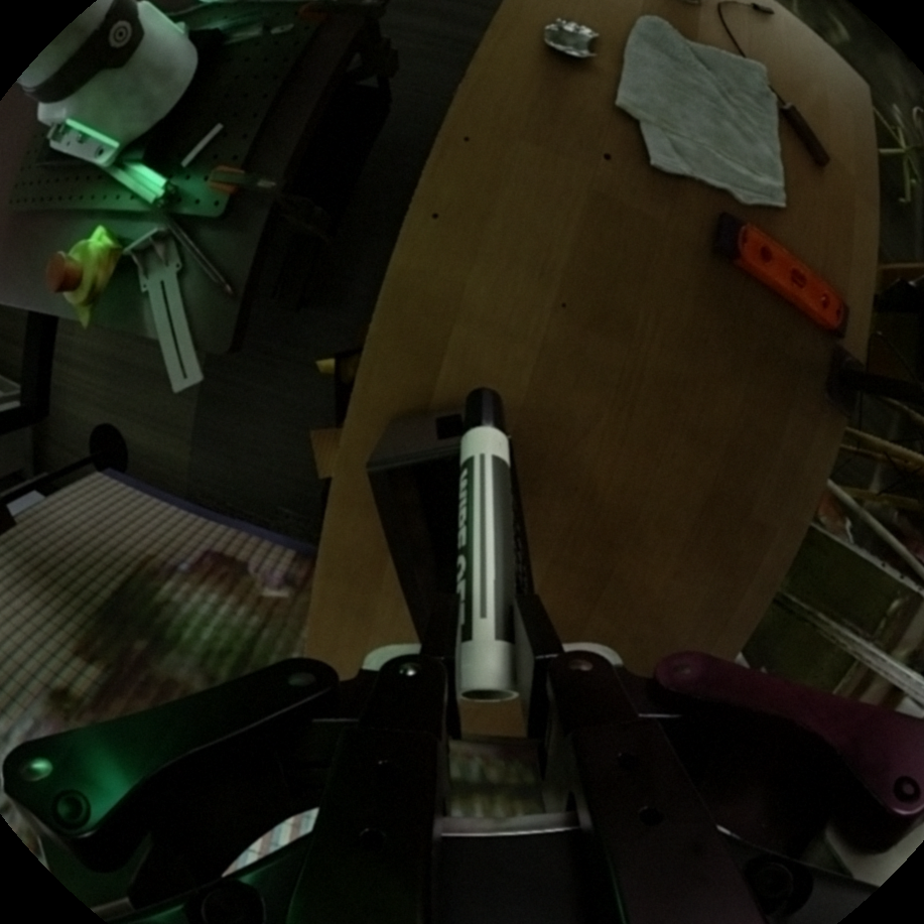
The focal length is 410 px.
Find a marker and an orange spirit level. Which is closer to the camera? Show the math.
Marker: pixel (491, 653), depth ~ 9.6 cm
Orange spirit level: pixel (794, 276), depth ~ 32.9 cm
Compare the depths: 9.6 < 32.9
Closer: marker
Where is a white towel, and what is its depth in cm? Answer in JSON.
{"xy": [716, 128], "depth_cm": 27.4}
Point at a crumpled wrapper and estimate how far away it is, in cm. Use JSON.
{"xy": [557, 37], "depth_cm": 24.2}
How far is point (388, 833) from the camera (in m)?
0.025
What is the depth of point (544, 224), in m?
0.307
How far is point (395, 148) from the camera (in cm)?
97.5
